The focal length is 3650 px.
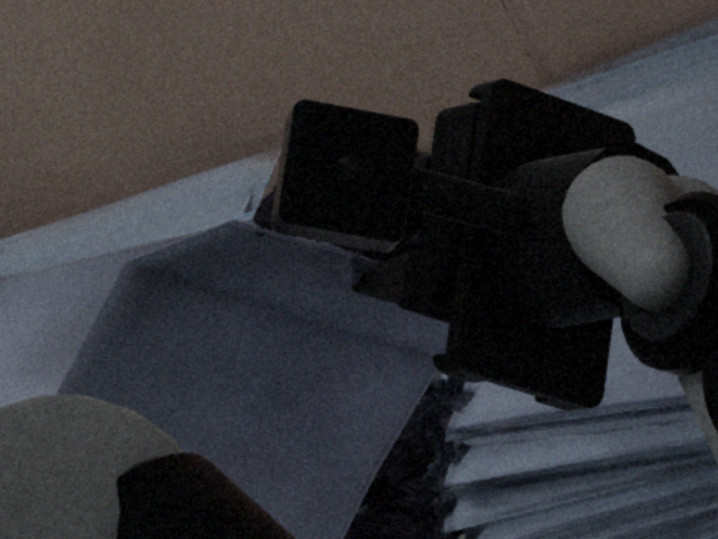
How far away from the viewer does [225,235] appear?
4.138 ft

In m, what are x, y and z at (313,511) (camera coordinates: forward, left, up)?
(1.401, 0.017, -0.093)

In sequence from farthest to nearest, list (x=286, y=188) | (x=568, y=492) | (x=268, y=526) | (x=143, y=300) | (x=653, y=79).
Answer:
(x=653, y=79) → (x=568, y=492) → (x=143, y=300) → (x=286, y=188) → (x=268, y=526)

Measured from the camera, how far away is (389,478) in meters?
1.50

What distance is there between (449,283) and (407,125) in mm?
71

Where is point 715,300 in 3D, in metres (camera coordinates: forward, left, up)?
(1.121, -0.110, -0.009)

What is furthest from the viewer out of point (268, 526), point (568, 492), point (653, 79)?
point (653, 79)

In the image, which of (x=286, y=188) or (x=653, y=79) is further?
(x=653, y=79)

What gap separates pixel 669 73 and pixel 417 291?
0.46 m

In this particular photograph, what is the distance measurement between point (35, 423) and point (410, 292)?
0.32 meters

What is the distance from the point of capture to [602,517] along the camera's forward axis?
1.48 metres

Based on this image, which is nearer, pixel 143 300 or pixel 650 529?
pixel 143 300

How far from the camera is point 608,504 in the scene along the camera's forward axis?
1.49 m

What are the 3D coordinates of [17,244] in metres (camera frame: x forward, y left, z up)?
(1.715, 0.161, 0.012)

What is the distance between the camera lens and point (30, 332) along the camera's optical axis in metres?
1.61

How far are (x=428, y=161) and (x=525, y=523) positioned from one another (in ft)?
0.96

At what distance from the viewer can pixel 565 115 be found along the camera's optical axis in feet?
4.10

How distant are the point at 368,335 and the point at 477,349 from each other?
0.16 meters

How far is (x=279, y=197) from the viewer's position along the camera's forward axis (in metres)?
1.18

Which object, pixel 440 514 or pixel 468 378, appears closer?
pixel 468 378

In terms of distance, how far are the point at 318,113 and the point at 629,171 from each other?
0.335 ft

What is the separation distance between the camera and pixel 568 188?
3.909ft

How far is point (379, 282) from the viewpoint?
4.180 feet
